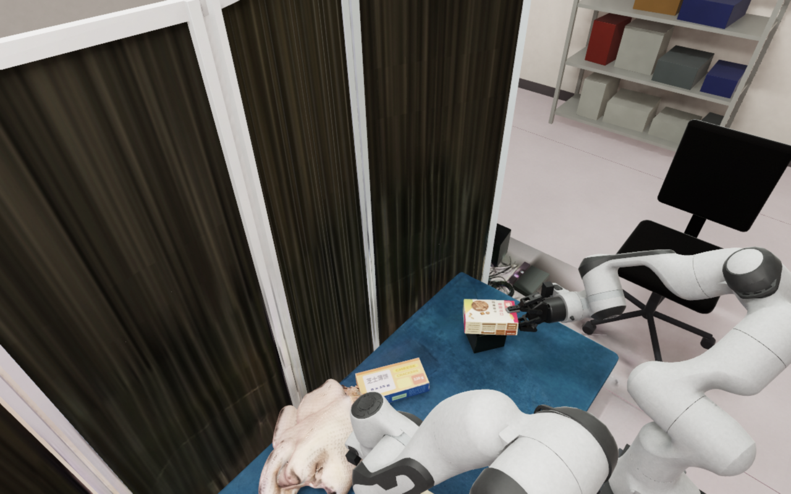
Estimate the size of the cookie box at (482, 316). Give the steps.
Physical size ≈ 15.3 cm
Opposite edges: (463, 316), (517, 318)
Apparent size = √((517 - 463)² + (318 - 316)²) = 54 px
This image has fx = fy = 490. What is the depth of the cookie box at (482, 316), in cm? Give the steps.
Depth = focal length × physical size / apparent size = 490 × 15.3 / 54 = 138.8 cm
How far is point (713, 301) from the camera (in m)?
2.015
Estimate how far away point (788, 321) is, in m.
0.940
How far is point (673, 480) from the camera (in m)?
1.093
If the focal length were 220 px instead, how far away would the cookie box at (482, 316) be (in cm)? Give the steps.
Depth = focal length × physical size / apparent size = 220 × 15.3 / 54 = 62.3 cm
